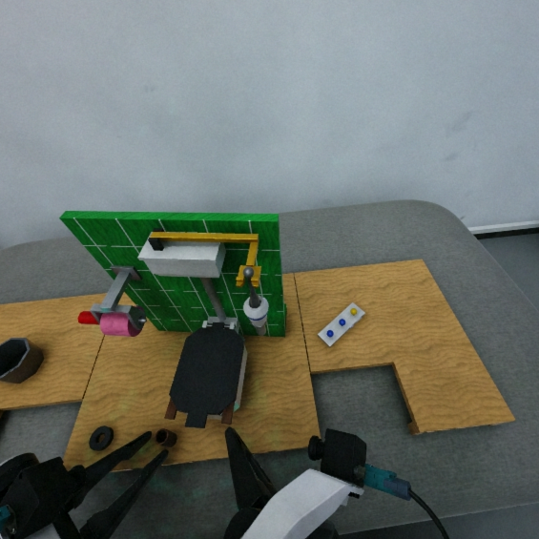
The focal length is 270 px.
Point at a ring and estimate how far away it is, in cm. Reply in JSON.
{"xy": [95, 442], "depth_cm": 31.7}
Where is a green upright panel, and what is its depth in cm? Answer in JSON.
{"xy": [188, 294], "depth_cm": 32.3}
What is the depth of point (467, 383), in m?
0.345
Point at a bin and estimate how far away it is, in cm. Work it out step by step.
Location: (23, 361)
Edges: (12, 337), (12, 383)
Size in the image = 383 − 337 = 46 px
True size ≈ 6.0 cm
Depth = focal length × true size ÷ size in the image = 270 × 6.0 ÷ 46 = 35.2 cm
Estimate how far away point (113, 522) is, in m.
0.235
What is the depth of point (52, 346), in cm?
40.4
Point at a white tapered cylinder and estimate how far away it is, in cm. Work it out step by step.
Location: (258, 313)
Edges: (243, 307), (267, 312)
Size in the image = √((267 − 243)² + (312 − 307)²) = 25 px
True size ≈ 2.0 cm
Depth = focal length × true size ÷ size in the image = 270 × 2.0 ÷ 25 = 21.6 cm
